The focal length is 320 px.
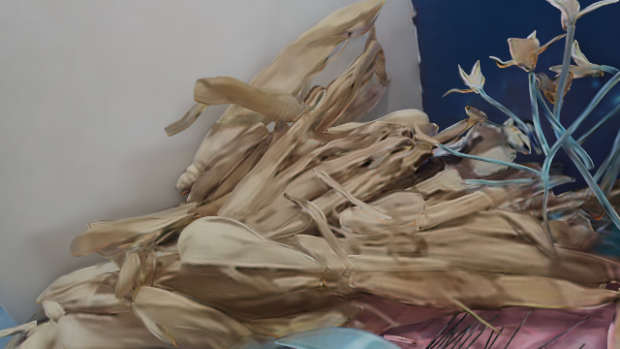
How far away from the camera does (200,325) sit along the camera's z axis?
0.599 ft

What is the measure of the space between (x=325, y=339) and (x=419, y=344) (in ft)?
0.278

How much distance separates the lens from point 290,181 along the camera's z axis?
0.263 metres

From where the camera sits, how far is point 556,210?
10.11 inches

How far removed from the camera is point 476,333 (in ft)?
0.675

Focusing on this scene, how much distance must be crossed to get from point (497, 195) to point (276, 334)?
201 mm

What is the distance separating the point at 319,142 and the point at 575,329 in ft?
0.708

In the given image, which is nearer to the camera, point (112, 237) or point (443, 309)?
point (112, 237)

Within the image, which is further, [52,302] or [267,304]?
[52,302]

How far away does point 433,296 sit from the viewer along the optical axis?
0.194m

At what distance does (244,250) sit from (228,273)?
0.016 meters

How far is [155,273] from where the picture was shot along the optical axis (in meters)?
0.228

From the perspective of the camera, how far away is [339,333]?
0.524 ft

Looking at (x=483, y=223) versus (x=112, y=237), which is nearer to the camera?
(x=112, y=237)

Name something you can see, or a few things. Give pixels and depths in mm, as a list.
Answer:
- flower branch [519,131]: 278 mm

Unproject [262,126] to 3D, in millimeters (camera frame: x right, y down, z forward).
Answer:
(-41, -41, 274)

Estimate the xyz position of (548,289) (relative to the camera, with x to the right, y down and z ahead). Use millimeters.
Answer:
(147, 71, 196)

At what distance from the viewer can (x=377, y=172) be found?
0.275 metres
